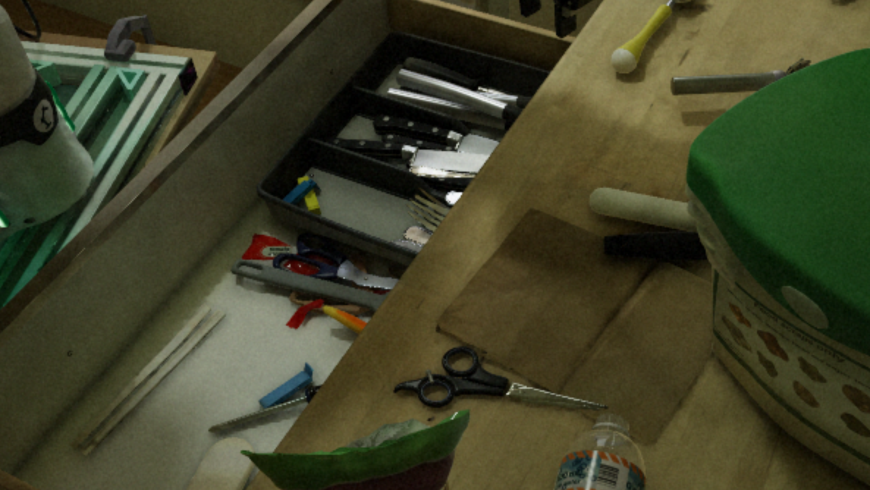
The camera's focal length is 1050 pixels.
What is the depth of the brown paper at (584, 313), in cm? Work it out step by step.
True span ≈ 21.0 cm
Edge pixels: (487, 260), (696, 375)
Span in pixels = √((696 − 487)² + (375 − 260)²) = 239 px
Distance = focal length × true span ÷ span in pixels = 1050 × 21.0 ÷ 239 = 92.3 cm
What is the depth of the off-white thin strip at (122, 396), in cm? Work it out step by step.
True span ≈ 20.0 cm
Edge pixels: (73, 448), (208, 306)
Span in pixels = √((208 − 73)² + (448 − 306)²) = 196 px
Distance = focal length × true span ÷ span in pixels = 1050 × 20.0 ÷ 196 = 107.1 cm
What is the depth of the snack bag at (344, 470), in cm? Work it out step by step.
True span ≈ 11.0 cm
Edge pixels: (261, 470), (450, 470)
Span in pixels = 450 − 261 = 189 px
Distance = focal length × true span ÷ span in pixels = 1050 × 11.0 ÷ 189 = 61.1 cm
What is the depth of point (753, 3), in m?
1.186
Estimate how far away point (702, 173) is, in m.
0.721
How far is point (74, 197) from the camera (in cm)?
115.2
